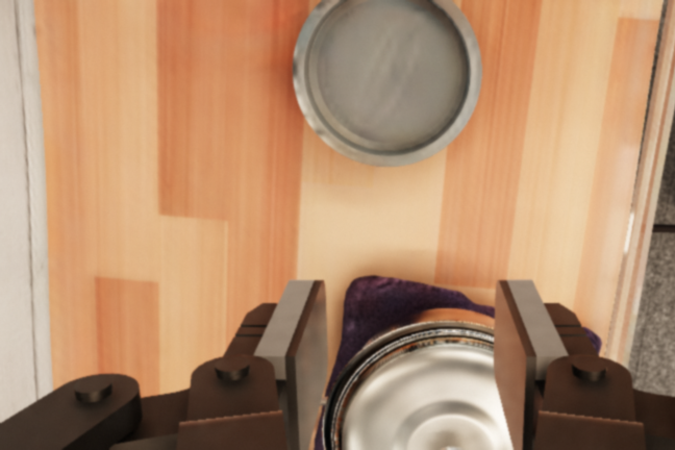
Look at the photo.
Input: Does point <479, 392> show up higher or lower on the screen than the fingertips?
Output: Lower
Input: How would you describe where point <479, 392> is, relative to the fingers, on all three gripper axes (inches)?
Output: Right: 1.0 inches / down: 3.0 inches / forward: 4.4 inches
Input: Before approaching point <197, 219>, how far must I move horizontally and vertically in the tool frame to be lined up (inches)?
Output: Left: 3.5 inches / down: 1.0 inches
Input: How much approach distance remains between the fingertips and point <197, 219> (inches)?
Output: 6.7 inches
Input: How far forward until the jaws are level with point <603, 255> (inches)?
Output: 6.4 inches
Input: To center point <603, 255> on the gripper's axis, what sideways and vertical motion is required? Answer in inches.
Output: Right: 3.2 inches / down: 1.5 inches
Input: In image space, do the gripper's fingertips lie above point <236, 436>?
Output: Yes
